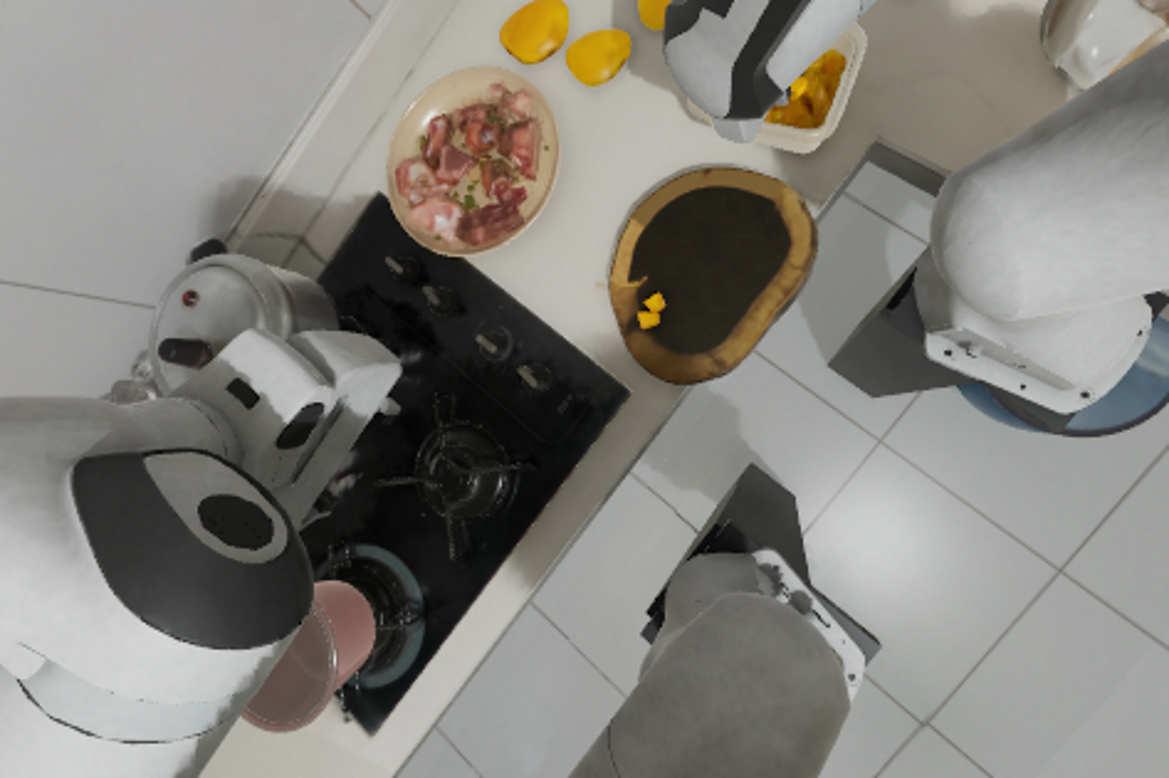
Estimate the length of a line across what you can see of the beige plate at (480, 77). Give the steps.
True span ≈ 25.6 cm
Edge pixels: (473, 67), (473, 256)
Span in the image = 256 - 67 = 189 px
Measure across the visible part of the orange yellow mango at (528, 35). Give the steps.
True span ≈ 9.9 cm
Edge pixels: (506, 51), (568, 10)
Span in the image = √((568 - 506)² + (51 - 10)²) = 74 px
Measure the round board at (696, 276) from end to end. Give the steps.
True span ≈ 26.4 cm
Edge pixels: (631, 355), (778, 179)
Span in the image = √((778 - 631)² + (355 - 179)²) = 229 px
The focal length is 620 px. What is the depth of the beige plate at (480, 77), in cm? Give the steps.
Depth = focal length · true span / span in the image = 620 · 25.6 / 189 = 84.0 cm
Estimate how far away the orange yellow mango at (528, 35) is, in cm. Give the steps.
Depth = focal length · true span / span in the image = 620 · 9.9 / 74 = 82.9 cm
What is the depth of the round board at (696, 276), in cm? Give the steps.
Depth = focal length · true span / span in the image = 620 · 26.4 / 229 = 71.5 cm
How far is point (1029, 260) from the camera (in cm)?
32.0
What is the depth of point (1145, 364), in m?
1.127
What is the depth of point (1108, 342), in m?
0.565
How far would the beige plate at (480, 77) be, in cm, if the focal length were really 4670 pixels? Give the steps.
Depth = focal length · true span / span in the image = 4670 · 25.6 / 189 = 632.6 cm
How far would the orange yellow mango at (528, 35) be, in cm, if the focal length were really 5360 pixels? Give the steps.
Depth = focal length · true span / span in the image = 5360 · 9.9 / 74 = 717.1 cm
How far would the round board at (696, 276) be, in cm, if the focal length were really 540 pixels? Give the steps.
Depth = focal length · true span / span in the image = 540 · 26.4 / 229 = 62.3 cm
